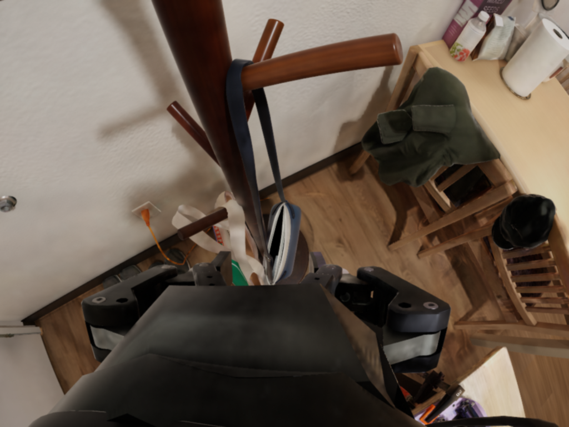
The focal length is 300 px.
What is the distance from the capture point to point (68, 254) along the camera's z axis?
0.868 metres

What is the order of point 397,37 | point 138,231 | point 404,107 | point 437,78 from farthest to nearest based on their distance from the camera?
point 138,231 → point 404,107 → point 437,78 → point 397,37

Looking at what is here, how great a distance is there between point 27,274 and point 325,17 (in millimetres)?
1268

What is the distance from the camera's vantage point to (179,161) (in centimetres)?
79.7

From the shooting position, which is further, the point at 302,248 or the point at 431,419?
the point at 302,248

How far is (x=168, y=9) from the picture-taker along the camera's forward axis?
12.2cm

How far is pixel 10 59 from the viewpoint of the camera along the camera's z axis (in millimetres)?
261

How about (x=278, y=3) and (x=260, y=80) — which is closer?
(x=260, y=80)

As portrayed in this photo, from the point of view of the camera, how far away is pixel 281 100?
0.787m

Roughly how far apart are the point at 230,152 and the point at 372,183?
4.283 feet

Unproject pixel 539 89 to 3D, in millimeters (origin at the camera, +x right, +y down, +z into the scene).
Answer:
(1048, -510, 812)

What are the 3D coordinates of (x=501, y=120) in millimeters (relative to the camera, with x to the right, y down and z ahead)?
(698, -299, 738)

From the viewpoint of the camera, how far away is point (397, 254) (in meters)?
1.390

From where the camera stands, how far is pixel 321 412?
26 mm

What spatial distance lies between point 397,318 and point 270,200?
4.460 ft

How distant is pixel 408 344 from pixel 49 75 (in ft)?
1.841

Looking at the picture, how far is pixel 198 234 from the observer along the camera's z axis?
53.6cm
